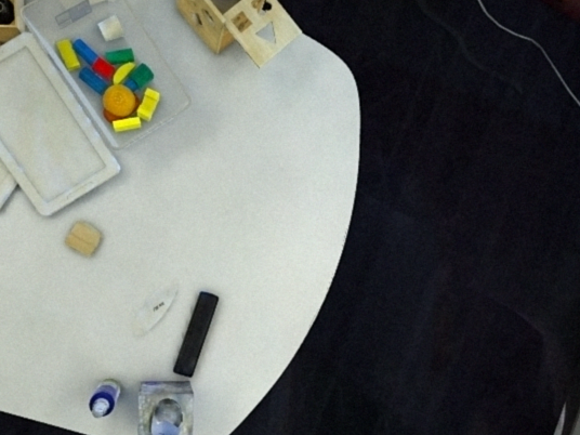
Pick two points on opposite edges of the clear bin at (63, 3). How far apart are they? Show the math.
Physical size ~ 20.4 cm
Opposite edges: (66, 83), (146, 30)
Apparent size = sqrt((146 - 66)**2 + (83 - 30)**2) = 96 px
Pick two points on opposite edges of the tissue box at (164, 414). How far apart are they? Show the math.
Physical size ~ 11.3 cm
Opposite edges: (138, 414), (193, 414)
Apparent size = 193 - 138 = 55 px
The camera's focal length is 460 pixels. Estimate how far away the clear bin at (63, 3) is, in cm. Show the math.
Distance = focal length * physical size / apparent size = 460 * 20.4 / 96 = 97.8 cm
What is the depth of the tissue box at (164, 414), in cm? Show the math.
Distance = focal length * physical size / apparent size = 460 * 11.3 / 55 = 94.5 cm
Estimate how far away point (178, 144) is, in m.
1.091
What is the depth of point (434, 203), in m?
2.036
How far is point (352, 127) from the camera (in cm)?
117.0
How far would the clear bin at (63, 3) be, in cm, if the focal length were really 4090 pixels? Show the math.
Distance = focal length * physical size / apparent size = 4090 * 20.4 / 96 = 869.1 cm
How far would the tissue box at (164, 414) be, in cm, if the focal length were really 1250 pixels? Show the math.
Distance = focal length * physical size / apparent size = 1250 * 11.3 / 55 = 256.8 cm
